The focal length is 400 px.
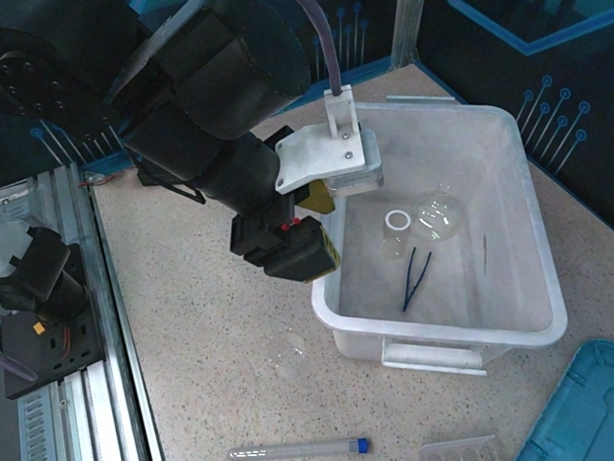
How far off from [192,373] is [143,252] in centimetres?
22.1

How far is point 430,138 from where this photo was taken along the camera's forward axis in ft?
1.884

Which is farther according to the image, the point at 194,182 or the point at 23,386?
the point at 23,386

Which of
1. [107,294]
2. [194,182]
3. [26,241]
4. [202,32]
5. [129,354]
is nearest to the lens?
[202,32]

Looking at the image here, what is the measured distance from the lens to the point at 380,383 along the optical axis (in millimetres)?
510

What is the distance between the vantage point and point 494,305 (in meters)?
0.500

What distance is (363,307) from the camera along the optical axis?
56.5 centimetres

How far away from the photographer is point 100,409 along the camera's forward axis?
51.3 centimetres

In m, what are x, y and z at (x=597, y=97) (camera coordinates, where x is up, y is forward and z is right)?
(0.190, 0.573, 0.415)

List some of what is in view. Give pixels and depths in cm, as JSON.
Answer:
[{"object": "blue tweezers", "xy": [411, 295], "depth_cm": 55.9}, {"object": "clear glass container", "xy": [445, 214], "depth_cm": 58.0}, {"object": "clear cylindrical container", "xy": [390, 233], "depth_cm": 56.0}, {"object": "clear test tube", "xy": [332, 447], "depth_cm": 45.9}]

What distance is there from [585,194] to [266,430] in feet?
1.987

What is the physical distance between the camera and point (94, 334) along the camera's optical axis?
1.780 ft

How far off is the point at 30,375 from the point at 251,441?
10.43 inches

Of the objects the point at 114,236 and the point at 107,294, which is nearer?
the point at 107,294

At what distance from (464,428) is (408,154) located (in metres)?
0.371

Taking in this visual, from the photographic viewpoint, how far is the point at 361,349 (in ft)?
1.561

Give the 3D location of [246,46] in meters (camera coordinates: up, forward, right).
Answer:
(0.090, 0.199, -0.030)

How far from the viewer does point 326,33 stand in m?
0.229
